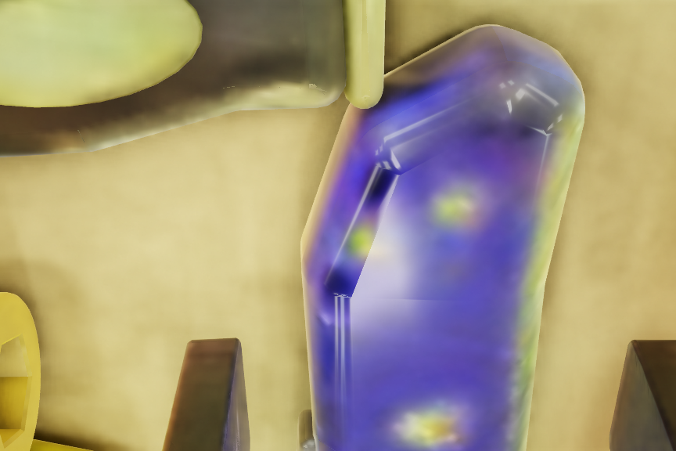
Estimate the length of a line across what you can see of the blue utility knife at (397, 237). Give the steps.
Physical size ≈ 3.3 cm
Opposite edges: (306, 221), (549, 264)
Size in the image = √((549 − 306)² + (264 − 221)²) = 247 px
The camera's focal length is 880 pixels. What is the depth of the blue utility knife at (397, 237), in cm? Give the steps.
Distance from the camera = focal length × physical size / size in the image = 880 × 3.3 / 247 = 11.8 cm
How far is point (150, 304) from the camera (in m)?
0.139
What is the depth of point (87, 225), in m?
0.131
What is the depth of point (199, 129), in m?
0.123
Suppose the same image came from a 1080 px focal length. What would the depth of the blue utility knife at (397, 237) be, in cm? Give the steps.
Distance from the camera = focal length × physical size / size in the image = 1080 × 3.3 / 247 = 14.4 cm
